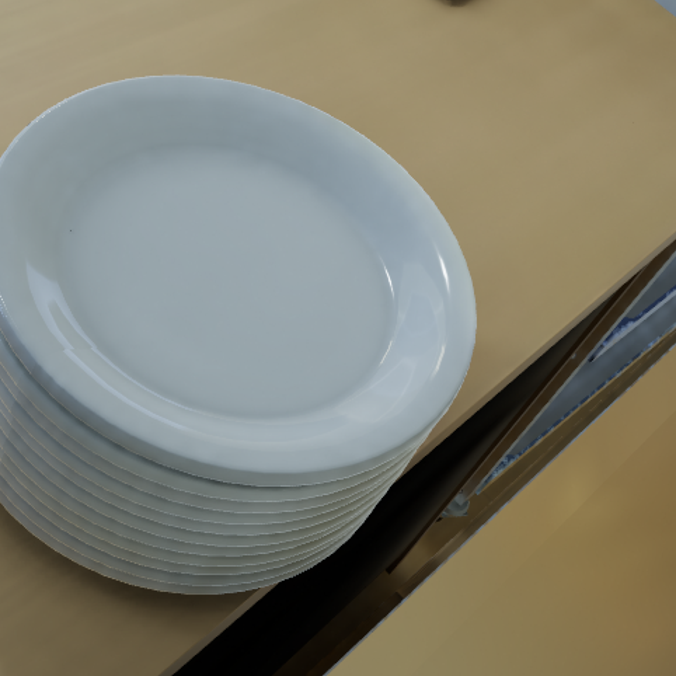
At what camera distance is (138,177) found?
1.604 feet

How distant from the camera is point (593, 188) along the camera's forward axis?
0.74 m

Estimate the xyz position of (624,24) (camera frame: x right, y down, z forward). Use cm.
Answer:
(21.2, -23.2, 87.4)

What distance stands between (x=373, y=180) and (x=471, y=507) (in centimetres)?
109.2

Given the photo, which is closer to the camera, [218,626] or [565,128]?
[218,626]

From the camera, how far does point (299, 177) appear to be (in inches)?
20.46

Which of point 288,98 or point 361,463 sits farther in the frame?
point 288,98

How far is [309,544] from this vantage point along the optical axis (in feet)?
1.53

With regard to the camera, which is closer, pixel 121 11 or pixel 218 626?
pixel 218 626

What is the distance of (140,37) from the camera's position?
26.98 inches

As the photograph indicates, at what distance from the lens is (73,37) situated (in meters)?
0.67

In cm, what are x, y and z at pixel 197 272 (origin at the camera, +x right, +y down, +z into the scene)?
(-5.6, -2.6, 46.9)

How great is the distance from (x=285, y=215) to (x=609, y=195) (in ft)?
1.01

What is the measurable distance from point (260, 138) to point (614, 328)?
77.8cm

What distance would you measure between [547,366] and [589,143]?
0.34m

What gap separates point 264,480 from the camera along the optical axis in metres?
0.41

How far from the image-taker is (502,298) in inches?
25.86
